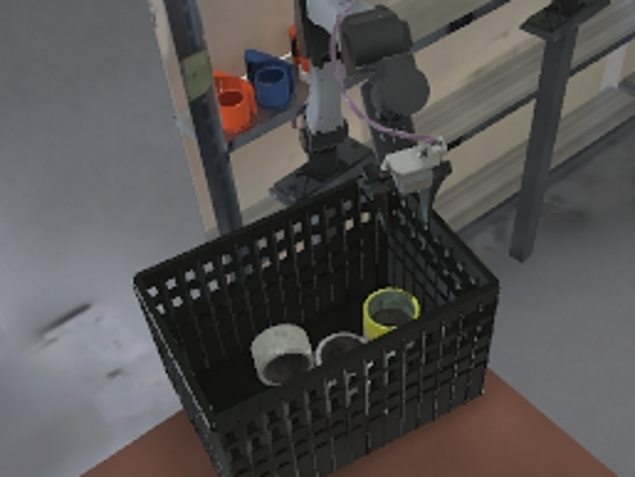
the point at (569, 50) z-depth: 1.96 m
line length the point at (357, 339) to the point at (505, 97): 1.33 m
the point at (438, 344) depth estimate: 1.04 m
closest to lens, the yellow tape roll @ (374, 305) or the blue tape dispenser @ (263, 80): the yellow tape roll
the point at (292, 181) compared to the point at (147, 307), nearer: the point at (147, 307)
